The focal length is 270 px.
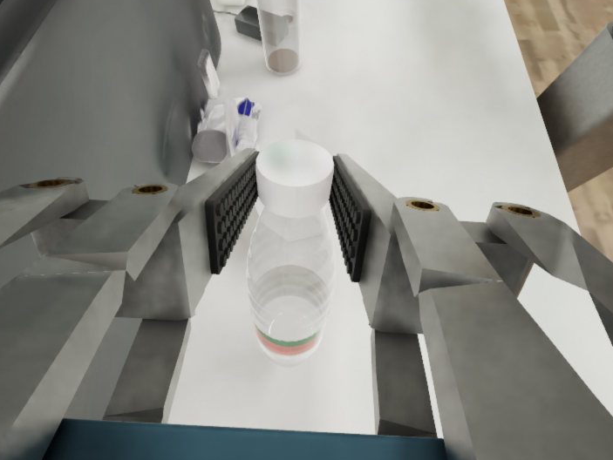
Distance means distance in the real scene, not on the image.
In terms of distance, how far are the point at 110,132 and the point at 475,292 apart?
33.5cm

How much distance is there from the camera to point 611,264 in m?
0.038

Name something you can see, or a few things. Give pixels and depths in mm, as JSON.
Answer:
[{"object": "clear tumbler", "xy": [287, 39], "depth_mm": 461}, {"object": "clear water bottle", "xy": [304, 244], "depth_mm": 132}]

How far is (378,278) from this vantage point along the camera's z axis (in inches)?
2.18

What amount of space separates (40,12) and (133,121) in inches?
4.33

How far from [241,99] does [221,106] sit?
0.041m

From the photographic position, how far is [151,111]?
329mm

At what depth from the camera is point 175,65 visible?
37.6 cm

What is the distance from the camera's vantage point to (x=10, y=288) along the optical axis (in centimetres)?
2.3

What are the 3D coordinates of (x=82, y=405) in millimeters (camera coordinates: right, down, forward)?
(-211, 165, 255)

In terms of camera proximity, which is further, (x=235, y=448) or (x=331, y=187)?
(x=331, y=187)

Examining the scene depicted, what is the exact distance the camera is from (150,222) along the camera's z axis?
0.037 m

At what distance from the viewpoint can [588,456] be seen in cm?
1.5

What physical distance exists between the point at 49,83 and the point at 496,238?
0.981 ft

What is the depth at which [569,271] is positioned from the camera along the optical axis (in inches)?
1.42

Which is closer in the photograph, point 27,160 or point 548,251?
point 548,251

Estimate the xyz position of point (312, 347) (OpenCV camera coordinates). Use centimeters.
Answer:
(0.5, 9.5, 22.7)

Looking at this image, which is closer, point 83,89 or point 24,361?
point 24,361
